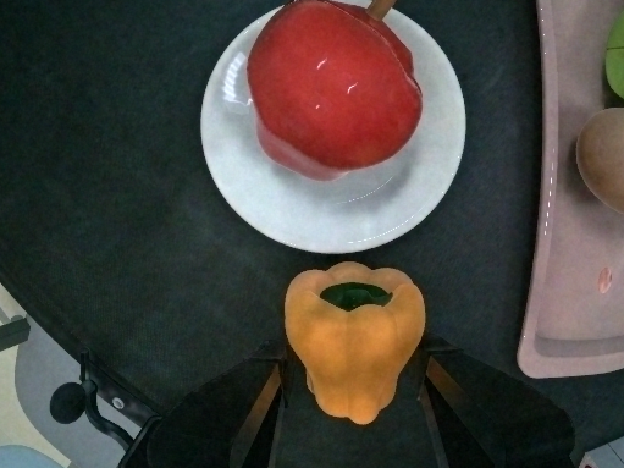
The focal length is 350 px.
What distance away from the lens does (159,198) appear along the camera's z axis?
0.142m

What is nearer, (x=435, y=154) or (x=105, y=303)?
(x=435, y=154)

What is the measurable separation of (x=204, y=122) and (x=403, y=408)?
0.159 metres

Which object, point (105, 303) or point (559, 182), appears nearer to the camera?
point (559, 182)

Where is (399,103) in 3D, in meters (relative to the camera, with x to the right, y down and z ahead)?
(0.023, -0.035, 0.087)

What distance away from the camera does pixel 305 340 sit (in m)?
0.101

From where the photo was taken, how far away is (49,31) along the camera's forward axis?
0.126 meters

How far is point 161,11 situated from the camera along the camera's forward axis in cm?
12.4

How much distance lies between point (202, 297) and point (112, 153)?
0.077m

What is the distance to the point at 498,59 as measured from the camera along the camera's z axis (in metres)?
0.120

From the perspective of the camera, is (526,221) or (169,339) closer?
(526,221)

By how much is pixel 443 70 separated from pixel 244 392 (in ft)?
0.411

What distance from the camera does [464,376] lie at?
0.279 ft

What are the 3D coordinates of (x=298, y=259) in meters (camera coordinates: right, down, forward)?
(-0.006, 0.010, 0.144)

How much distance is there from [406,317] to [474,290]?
6.0cm

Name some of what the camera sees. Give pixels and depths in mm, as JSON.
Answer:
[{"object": "red toy fruit", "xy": [340, 82], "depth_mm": 79}, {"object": "yellow-orange toy", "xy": [376, 339], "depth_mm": 95}]

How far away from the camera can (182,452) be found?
0.198ft

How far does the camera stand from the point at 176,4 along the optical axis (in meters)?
0.123
